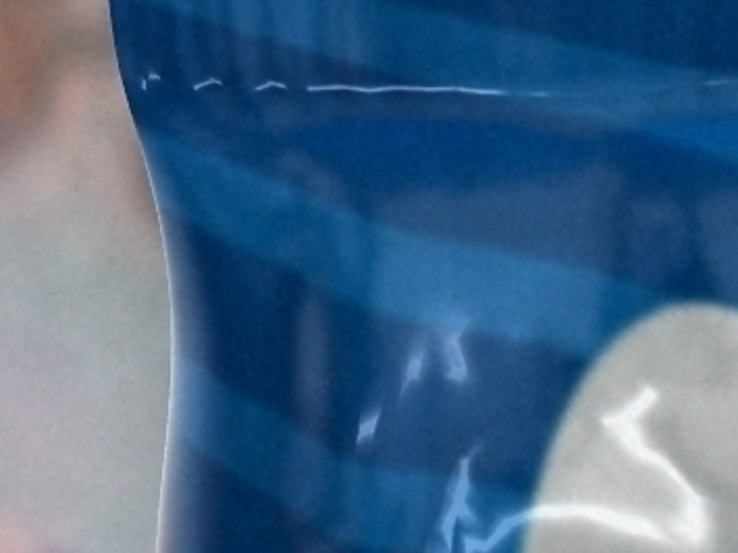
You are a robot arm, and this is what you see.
### Need depth of point (252, 140) from the camera. Give it in m.
0.141 metres.

### Need depth of point (219, 420) from the camera. Give it in m.
0.135 metres.

### Need depth of point (111, 450) from the camera. Give it in m.
0.203 metres.

### Need depth of point (146, 281) from the camera. Give it in m.
0.199 metres.

